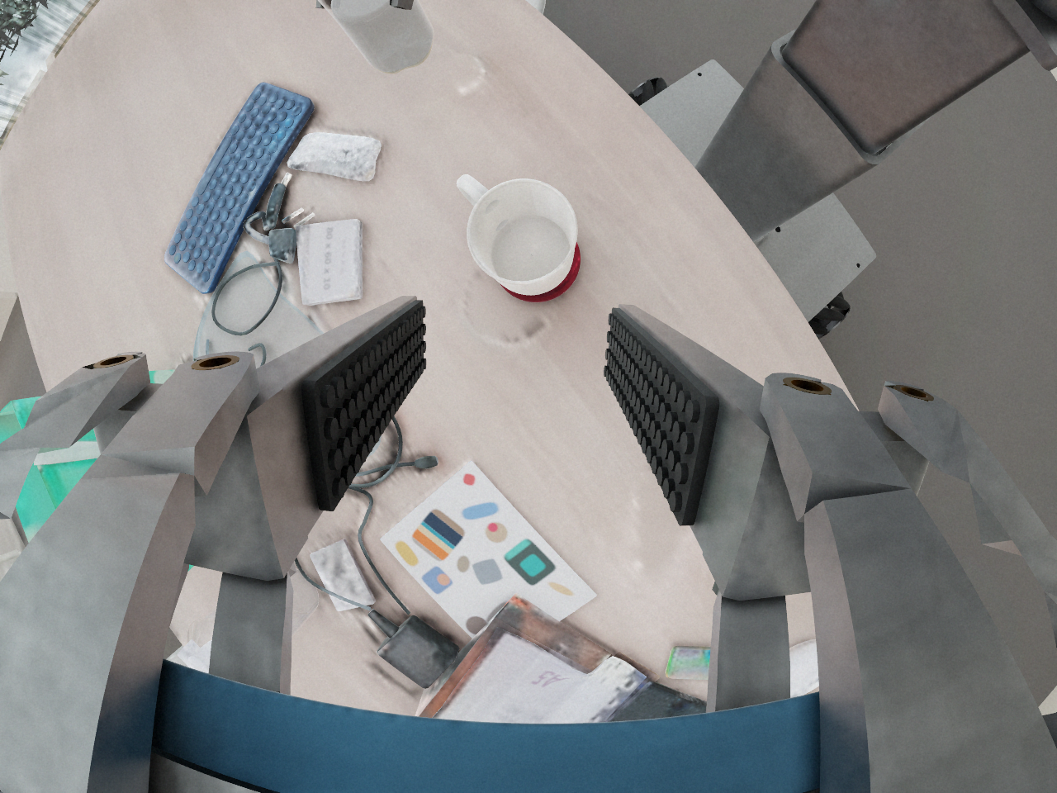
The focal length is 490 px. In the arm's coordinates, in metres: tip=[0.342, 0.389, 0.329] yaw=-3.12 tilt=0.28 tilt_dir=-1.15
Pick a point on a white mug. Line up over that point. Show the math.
White mug: pixel (533, 215)
Spot straight below the gripper: (557, 350)
Gap right in the picture: about -0.027 m
Gap up in the picture: about 0.131 m
Picture right, in the arm's axes = (cos(yaw), sin(yaw)) = (cos(-3.12), sin(-3.12)) = (-1.000, -0.022)
Picture up, in the arm's axes = (-sin(yaw), cos(yaw)) = (0.022, -1.000)
Move = gap right * picture right + gap up * picture up = -0.027 * (-1.000, -0.022) + 0.131 * (0.022, -1.000) = (0.030, -0.130) m
Goal = tip + move = (0.342, 0.389) + (0.030, -0.130) = (0.372, 0.259) m
Distance to move = sqrt(0.030^2 + (-0.130)^2) = 0.133 m
Lined up already (within 0.02 m)? 0.133 >= 0.02, so no
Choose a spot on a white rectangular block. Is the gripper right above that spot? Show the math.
White rectangular block: pixel (343, 263)
Spot straight below the gripper: (557, 350)
Gap right in the picture: about -0.230 m
Gap up in the picture: about 0.086 m
Picture right, in the arm's axes = (cos(yaw), sin(yaw)) = (cos(-3.12), sin(-3.12)) = (-1.000, -0.022)
Picture up, in the arm's axes = (-sin(yaw), cos(yaw)) = (0.022, -1.000)
Move = gap right * picture right + gap up * picture up = -0.230 * (-1.000, -0.022) + 0.086 * (0.022, -1.000) = (0.232, -0.081) m
Goal = tip + move = (0.342, 0.389) + (0.232, -0.081) = (0.574, 0.308) m
Distance to move = sqrt(0.232^2 + (-0.081)^2) = 0.246 m
Lined up (within 0.02 m)? 0.246 >= 0.02, so no
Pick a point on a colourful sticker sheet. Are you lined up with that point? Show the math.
Colourful sticker sheet: pixel (465, 538)
Spot straight below the gripper: (557, 350)
Gap right in the picture: about -0.088 m
Gap up in the picture: about -0.202 m
Picture right, in the arm's axes = (cos(yaw), sin(yaw)) = (cos(-3.12), sin(-3.12)) = (-1.000, -0.022)
Picture up, in the arm's axes = (-sin(yaw), cos(yaw)) = (0.022, -1.000)
Move = gap right * picture right + gap up * picture up = -0.088 * (-1.000, -0.022) + (-0.202) * (0.022, -1.000) = (0.084, 0.204) m
Goal = tip + move = (0.342, 0.389) + (0.084, 0.204) = (0.426, 0.593) m
Distance to move = sqrt(0.084^2 + 0.204^2) = 0.221 m
Lined up (within 0.02 m)? 0.221 >= 0.02, so no
